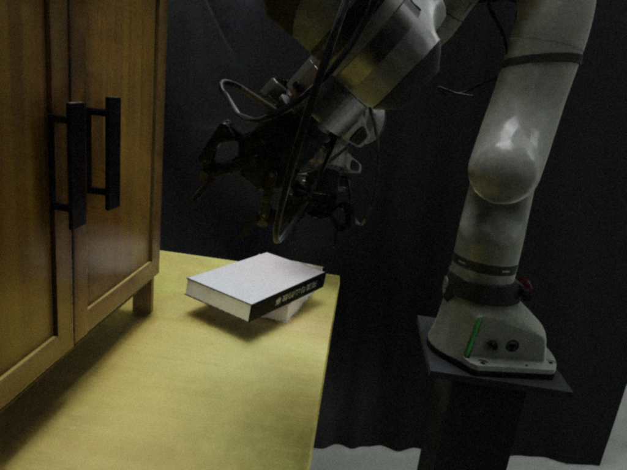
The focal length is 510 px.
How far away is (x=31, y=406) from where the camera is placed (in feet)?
2.142

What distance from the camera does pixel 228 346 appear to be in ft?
2.811

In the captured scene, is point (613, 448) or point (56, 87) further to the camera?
point (613, 448)

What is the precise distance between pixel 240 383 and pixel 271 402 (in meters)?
0.063

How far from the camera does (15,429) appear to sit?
610 millimetres

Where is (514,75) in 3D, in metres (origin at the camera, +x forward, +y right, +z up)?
(0.773, 0.306, 0.244)

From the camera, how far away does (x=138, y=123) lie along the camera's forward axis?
2.498 ft

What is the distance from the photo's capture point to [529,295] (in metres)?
0.863

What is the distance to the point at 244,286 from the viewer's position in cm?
92.6

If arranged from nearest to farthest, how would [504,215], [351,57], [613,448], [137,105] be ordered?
1. [351,57]
2. [137,105]
3. [504,215]
4. [613,448]

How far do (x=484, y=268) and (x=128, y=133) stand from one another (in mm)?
601

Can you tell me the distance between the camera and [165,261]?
120.9cm

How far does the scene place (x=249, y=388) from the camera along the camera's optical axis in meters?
0.747

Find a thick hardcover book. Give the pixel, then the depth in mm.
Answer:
[253,278], 966 mm

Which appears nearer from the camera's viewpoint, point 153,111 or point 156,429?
point 156,429

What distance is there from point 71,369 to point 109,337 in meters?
0.104

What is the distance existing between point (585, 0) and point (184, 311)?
0.835 meters

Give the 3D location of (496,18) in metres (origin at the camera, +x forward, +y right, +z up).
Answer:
(0.808, 0.292, 0.346)
